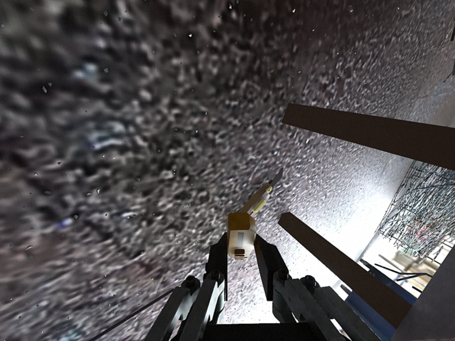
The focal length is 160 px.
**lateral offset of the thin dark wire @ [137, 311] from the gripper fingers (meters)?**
left by 0.148

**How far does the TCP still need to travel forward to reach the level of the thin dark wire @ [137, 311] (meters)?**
0.073

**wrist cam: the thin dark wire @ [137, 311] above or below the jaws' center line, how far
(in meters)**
down by 0.162

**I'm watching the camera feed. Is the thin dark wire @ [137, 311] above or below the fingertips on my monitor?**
below

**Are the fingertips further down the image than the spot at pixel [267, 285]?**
no

